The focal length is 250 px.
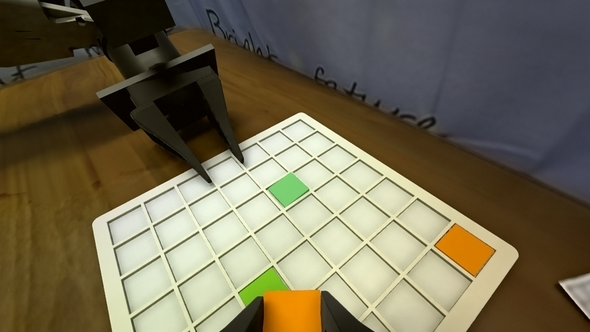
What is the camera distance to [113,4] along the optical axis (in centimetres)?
14.1

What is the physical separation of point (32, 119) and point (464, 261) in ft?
1.728

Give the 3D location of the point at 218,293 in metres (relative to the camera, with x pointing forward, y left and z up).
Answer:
(0.160, 0.050, -0.083)

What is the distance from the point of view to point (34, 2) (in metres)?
0.197

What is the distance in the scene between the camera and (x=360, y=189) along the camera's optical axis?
20.8cm

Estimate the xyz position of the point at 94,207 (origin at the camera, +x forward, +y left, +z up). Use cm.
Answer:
(22.3, 18.2, -3.8)

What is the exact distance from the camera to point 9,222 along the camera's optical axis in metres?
0.219

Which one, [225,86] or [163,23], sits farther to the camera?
[225,86]

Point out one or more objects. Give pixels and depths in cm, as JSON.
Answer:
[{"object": "green square tile", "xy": [292, 189], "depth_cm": 20.8}]

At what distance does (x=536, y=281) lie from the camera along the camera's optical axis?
0.151 m

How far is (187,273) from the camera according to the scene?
0.171 metres

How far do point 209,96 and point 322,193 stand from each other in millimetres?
130

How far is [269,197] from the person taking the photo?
8.14 inches

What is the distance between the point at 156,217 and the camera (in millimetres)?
206

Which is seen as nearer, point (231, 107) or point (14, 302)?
point (14, 302)

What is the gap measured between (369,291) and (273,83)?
29.5cm

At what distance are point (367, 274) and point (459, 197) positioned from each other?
103 millimetres

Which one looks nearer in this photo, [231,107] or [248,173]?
[248,173]
